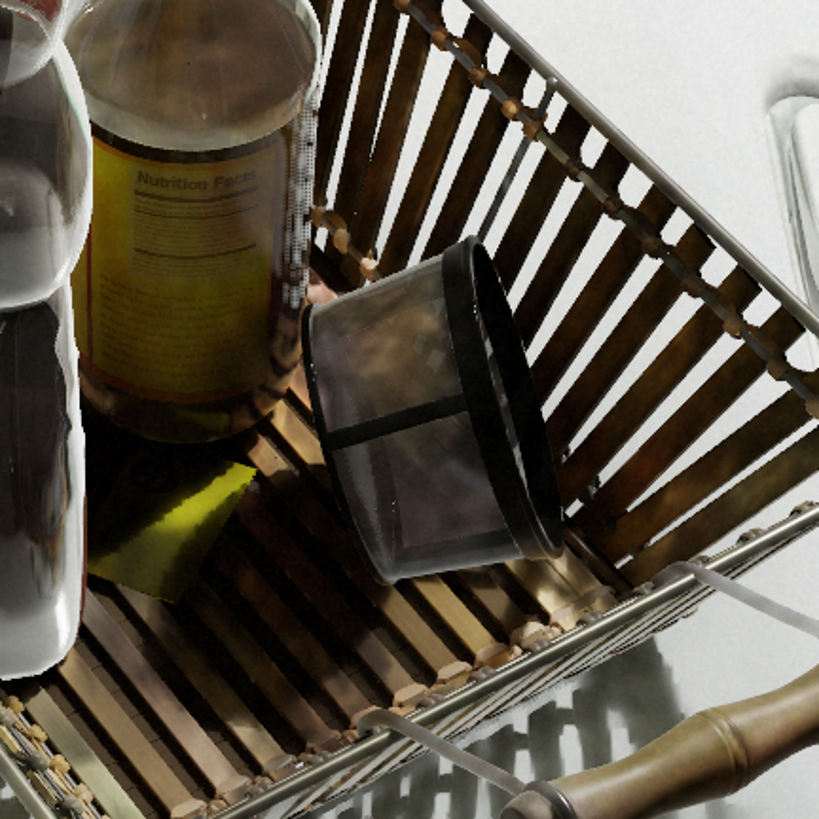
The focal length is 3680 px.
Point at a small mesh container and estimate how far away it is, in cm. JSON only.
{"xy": [480, 459], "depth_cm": 95.0}
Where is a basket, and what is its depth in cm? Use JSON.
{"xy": [260, 668], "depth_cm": 99.3}
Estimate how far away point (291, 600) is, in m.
1.013
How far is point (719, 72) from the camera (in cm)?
116.2
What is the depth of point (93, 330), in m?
1.015
